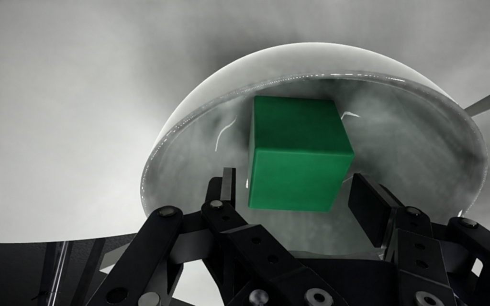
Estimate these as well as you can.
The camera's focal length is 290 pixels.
The distance separating the spot at pixel [324, 243] from the fingertips is 61 millimetres.
Projected onto the approach axis, the distance from the fingertips to the spot at pixel [76, 21] comes to 21 millimetres.
Distance from the claw tips to the spot at pixel [376, 147] is estimated at 64 millimetres.
Pointing the fingers straight at the spot at pixel [76, 21] calls for a shift of 115 millimetres to the left and 87 millimetres up.
